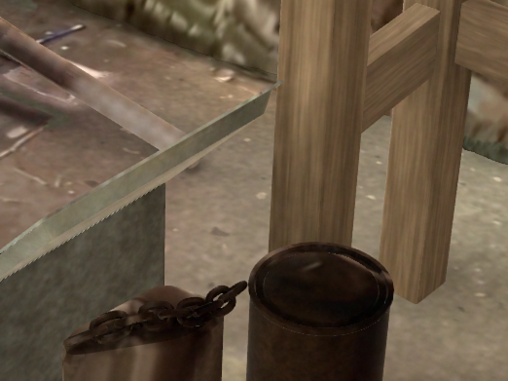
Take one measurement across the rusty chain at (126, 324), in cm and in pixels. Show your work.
Actual size: about 11.9 cm
Edges: (65, 339), (236, 299)
Apparent size = sqrt((236 - 65)^2 + (339 - 299)^2) = 176 px
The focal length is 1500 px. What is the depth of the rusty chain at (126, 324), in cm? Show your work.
Distance from the camera = focal length * actual size / apparent size = 1500 * 11.9 / 176 = 101.4 cm
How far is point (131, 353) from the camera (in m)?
0.97
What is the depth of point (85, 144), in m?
1.54
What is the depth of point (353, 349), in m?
1.00
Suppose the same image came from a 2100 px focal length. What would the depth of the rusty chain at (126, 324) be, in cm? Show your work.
Distance from the camera = focal length * actual size / apparent size = 2100 * 11.9 / 176 = 142.0 cm
